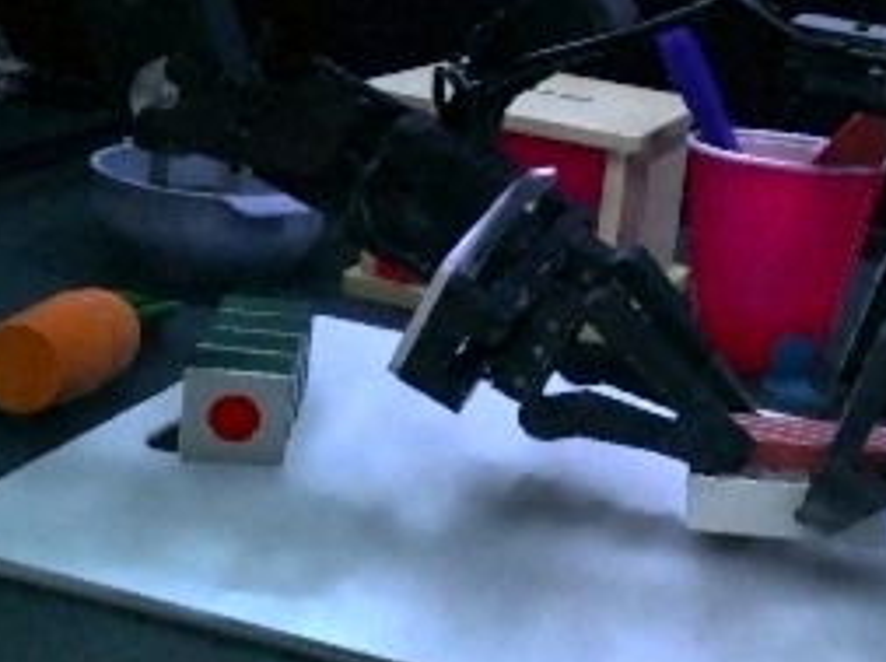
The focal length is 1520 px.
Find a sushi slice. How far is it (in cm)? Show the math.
Location: (246, 418)
Edges: (231, 465), (240, 350)
Size in the image = √((240 − 231)² + (465 − 350)²) = 115 px
Real size ≈ 4.1 cm
Distance from the camera = focal length × real size / size in the image = 1520 × 4.1 / 115 = 54.2 cm
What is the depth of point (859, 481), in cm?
48.5
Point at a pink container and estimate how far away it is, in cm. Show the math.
Location: (761, 243)
Edges: (690, 236), (846, 281)
Size in the image = √((846 − 690)² + (281 − 236)²) = 162 px
Real size ≈ 7.8 cm
Distance from the camera = focal length × real size / size in the image = 1520 × 7.8 / 162 = 73.2 cm
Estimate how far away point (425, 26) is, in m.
1.06
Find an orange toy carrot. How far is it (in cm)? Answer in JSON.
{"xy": [124, 320], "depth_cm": 61.4}
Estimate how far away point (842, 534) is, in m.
0.52
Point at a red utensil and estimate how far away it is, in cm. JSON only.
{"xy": [856, 138], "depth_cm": 68.2}
